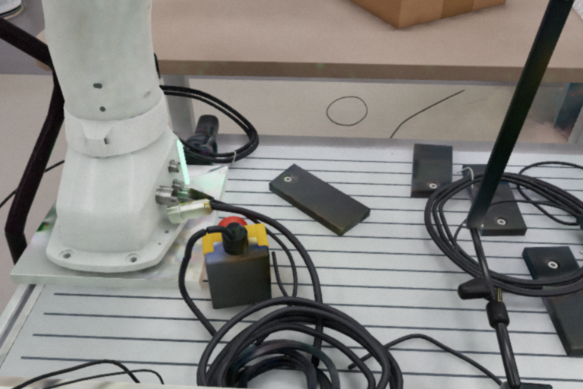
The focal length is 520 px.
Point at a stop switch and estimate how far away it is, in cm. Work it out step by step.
Position in the image: (233, 285)
Edge pixels: (231, 215), (244, 305)
Size in the image = sqrt((244 - 231)**2 + (305 - 215)**2) = 91 px
Actual size ~ 11.0 cm
Depth = focal length * actual size / size in the image = 520 * 11.0 / 91 = 62.9 cm
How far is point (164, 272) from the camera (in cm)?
62.0
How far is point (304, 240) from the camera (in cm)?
68.7
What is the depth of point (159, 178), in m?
0.63
